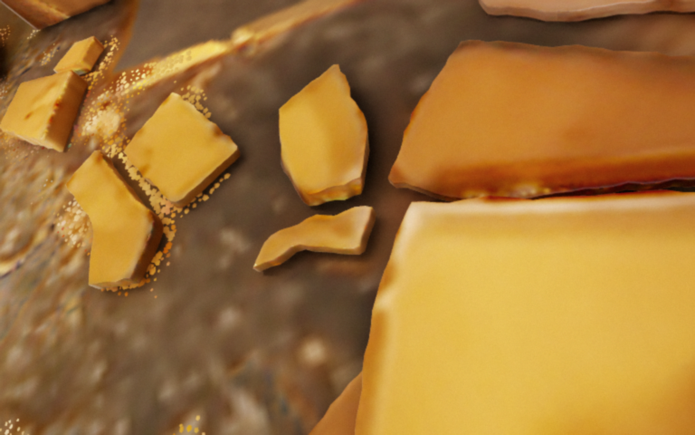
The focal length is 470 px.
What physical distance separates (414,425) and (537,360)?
0.02 m

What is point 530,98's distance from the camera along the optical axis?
4.04 inches

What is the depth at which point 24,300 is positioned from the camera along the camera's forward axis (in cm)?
14.4

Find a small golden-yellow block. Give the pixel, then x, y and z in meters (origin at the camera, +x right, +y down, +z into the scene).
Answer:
(158, 152), at (-0.057, -0.019, 0.141)

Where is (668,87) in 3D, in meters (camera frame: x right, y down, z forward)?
(0.063, -0.025, 0.092)

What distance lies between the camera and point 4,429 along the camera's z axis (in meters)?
0.12

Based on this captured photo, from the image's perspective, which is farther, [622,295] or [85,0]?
[85,0]

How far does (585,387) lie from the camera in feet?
0.21

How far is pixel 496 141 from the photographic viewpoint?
4.01 inches

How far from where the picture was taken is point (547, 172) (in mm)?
95

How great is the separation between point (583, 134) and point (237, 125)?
3.69 inches

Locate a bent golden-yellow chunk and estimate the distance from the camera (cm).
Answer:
[125,227], 13.2 cm

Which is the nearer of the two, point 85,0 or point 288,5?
point 288,5

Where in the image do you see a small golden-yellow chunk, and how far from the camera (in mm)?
(77, 57), 183 mm

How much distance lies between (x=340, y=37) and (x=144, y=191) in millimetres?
76

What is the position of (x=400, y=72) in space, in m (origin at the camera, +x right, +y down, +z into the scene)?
(0.014, -0.039, 0.125)

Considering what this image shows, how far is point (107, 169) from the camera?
0.480 ft

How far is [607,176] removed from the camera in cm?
9.0

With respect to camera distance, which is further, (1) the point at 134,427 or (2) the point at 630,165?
(1) the point at 134,427

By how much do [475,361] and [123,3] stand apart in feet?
0.68
